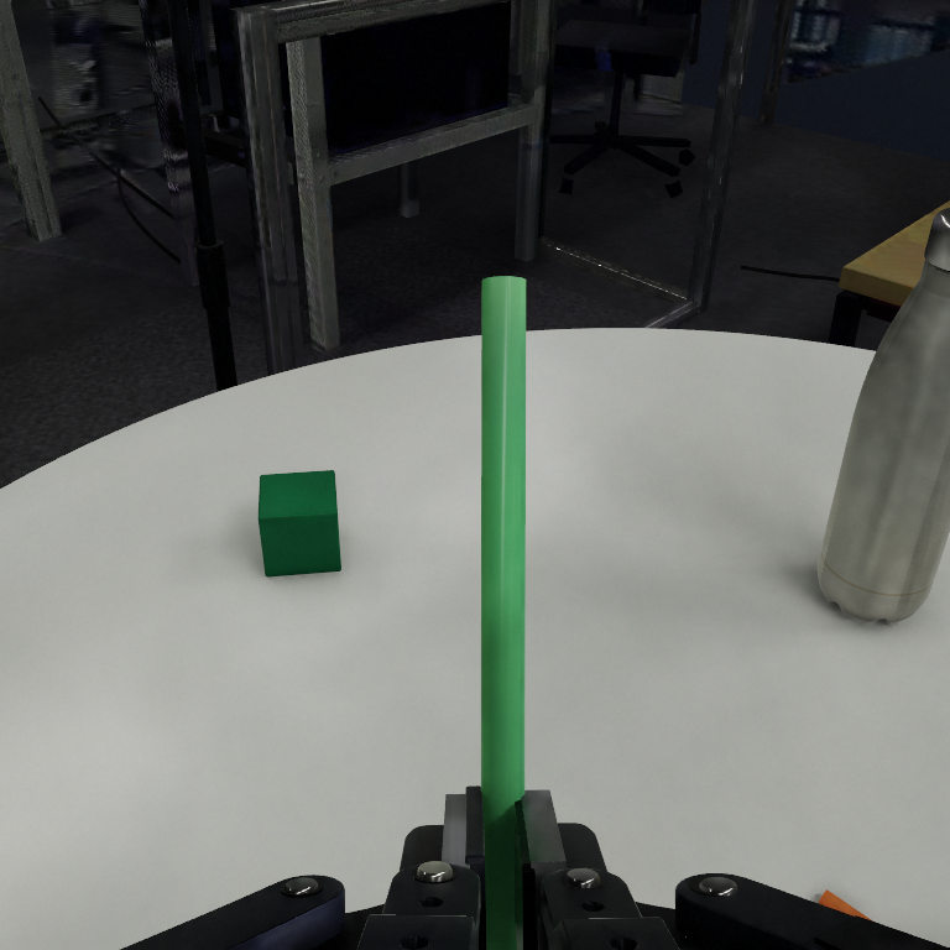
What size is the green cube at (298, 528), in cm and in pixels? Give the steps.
Real size: about 6.7 cm
Edges: (295, 472), (302, 573)
Size in pixels = sqrt((302 - 295)^2 + (573 - 472)^2) = 101 px
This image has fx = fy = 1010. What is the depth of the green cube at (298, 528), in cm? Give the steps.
Distance = focal length * real size / size in pixels = 1010 * 6.7 / 101 = 67.0 cm
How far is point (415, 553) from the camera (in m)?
0.685
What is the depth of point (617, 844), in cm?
50.1
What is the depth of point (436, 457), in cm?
78.3
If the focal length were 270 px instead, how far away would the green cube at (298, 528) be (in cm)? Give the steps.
Distance = focal length * real size / size in pixels = 270 * 6.7 / 101 = 17.9 cm
